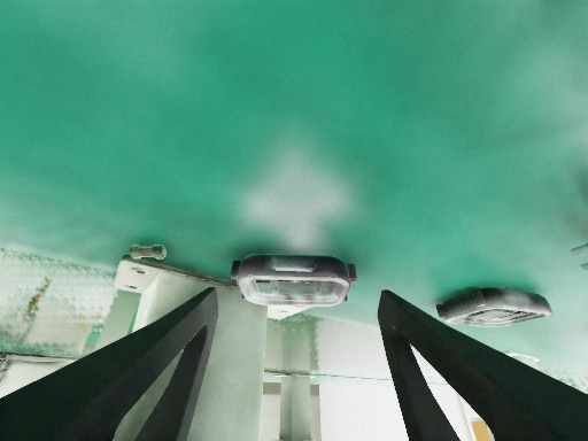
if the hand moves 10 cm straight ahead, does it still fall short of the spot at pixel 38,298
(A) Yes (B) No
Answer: (B) No
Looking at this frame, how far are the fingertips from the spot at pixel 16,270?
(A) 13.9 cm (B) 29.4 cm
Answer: (A) 13.9 cm
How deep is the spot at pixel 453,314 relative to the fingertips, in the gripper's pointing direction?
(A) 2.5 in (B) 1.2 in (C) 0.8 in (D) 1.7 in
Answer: (C) 0.8 in
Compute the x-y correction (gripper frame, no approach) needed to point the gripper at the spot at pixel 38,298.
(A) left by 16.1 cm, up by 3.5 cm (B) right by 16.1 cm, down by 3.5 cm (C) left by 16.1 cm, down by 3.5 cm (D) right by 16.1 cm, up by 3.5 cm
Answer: (C) left by 16.1 cm, down by 3.5 cm
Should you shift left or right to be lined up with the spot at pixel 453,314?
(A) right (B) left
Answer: (A) right
